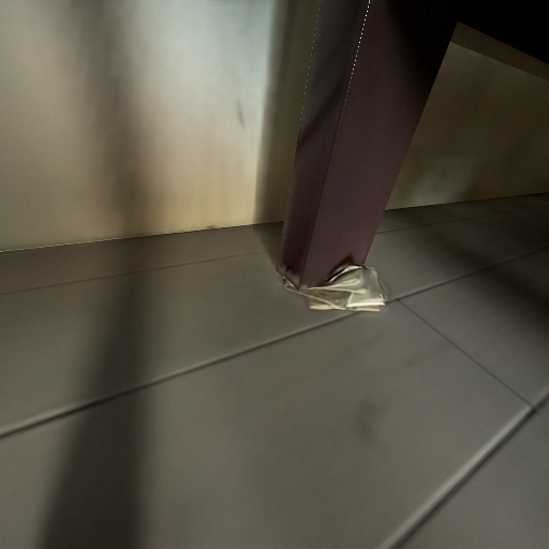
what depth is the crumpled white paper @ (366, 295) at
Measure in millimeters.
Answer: Depth: 325 mm.
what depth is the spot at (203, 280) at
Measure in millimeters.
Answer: Depth: 322 mm.
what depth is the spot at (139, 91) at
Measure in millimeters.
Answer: Depth: 295 mm.
